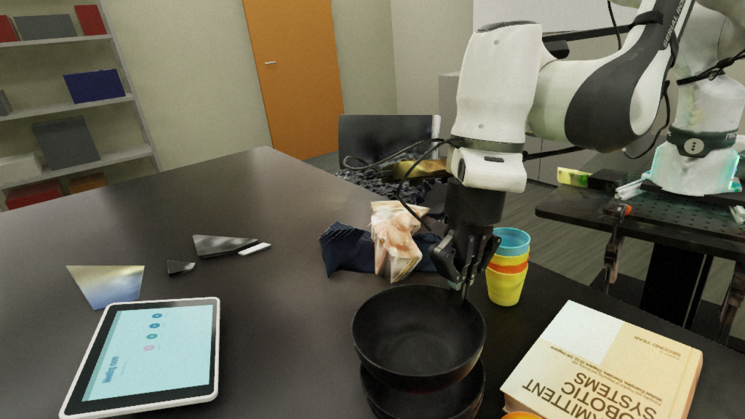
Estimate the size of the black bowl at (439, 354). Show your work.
Physical span ≈ 16.8 cm
Edge pixels: (352, 338), (485, 338)
Span in the image = 485 − 352 = 133 px
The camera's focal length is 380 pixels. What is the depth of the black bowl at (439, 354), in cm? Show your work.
Depth = focal length × physical span / span in the image = 380 × 16.8 / 133 = 48.0 cm
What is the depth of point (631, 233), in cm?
84.5
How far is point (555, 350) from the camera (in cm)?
57.7
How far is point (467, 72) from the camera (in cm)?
43.2
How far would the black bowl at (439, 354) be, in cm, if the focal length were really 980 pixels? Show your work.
Depth = focal length × physical span / span in the image = 980 × 16.8 / 133 = 123.8 cm
